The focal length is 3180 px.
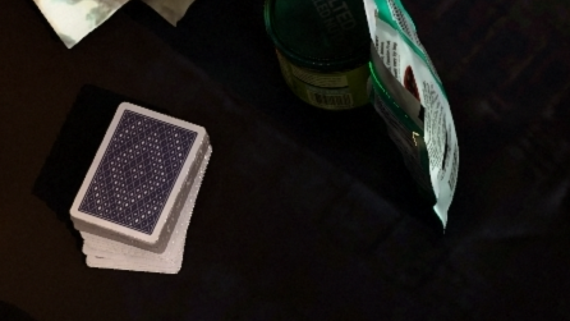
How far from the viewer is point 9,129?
2152 millimetres

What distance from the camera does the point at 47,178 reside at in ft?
7.00

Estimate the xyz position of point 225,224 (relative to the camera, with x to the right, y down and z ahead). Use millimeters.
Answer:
(-39, 42, 2104)

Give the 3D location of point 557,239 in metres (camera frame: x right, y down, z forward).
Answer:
(0.178, 0.052, 2.072)

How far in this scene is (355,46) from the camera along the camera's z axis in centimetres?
207.1

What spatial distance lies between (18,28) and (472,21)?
0.31m

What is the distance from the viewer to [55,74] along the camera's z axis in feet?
7.10

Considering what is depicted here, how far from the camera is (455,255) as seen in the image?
2.08 m

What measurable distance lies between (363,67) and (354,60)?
15 mm

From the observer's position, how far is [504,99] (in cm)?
211.8

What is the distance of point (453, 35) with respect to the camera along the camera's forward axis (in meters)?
2.14

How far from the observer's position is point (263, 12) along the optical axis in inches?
85.27

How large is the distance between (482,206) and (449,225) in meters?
0.03

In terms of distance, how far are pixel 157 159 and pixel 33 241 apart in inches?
3.93
